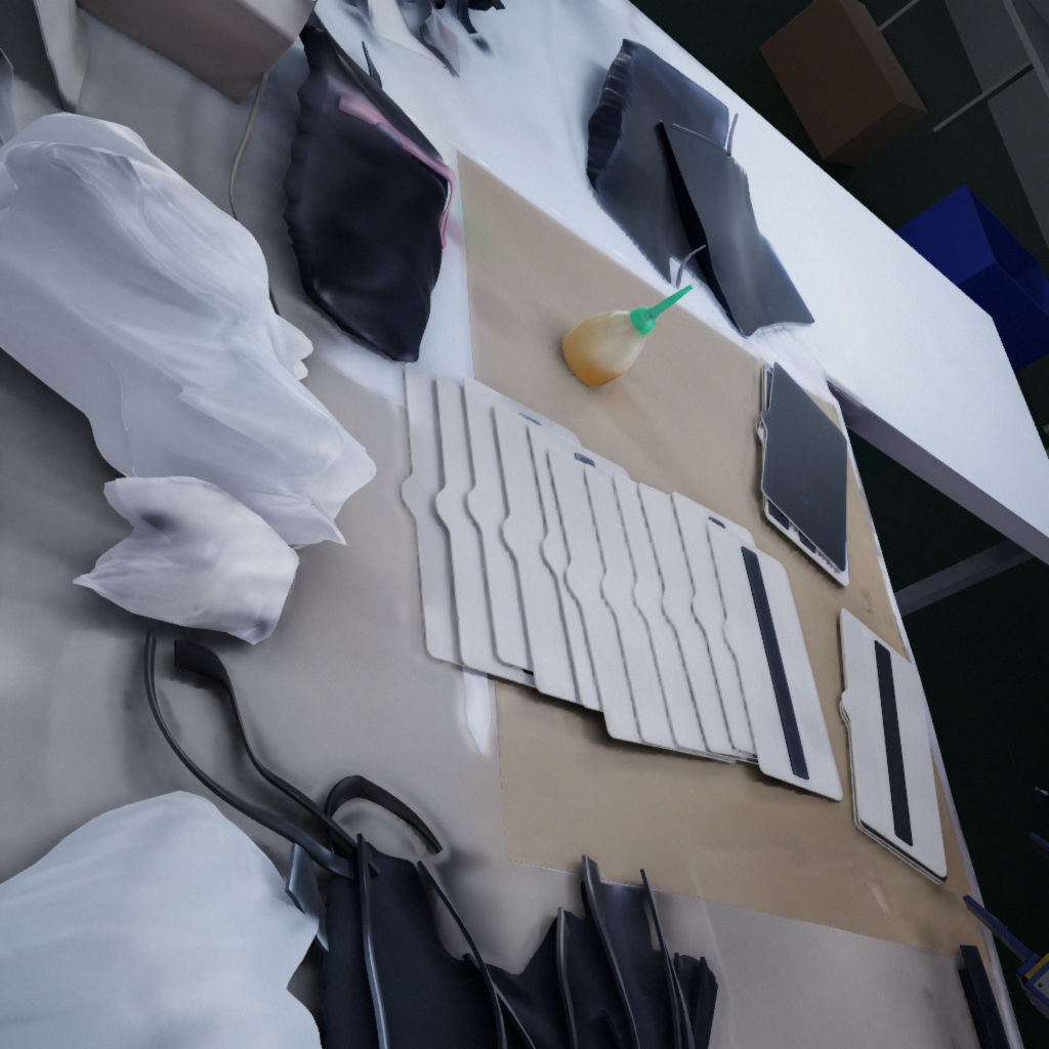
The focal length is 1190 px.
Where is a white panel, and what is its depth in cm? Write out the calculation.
Location: (802, 754)
Edge pixels: (738, 536), (802, 787)
Size in pixels = √((802 − 738)² + (787 − 536)²) = 259 px
Real size ≈ 28.0 cm
Distance = focal length × real size / size in pixels = 1190 × 28.0 / 259 = 128.6 cm
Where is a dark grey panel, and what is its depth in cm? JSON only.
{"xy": [817, 463], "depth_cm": 153.0}
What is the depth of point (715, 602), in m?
1.194
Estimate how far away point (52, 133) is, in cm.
71.9
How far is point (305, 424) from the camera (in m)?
0.728
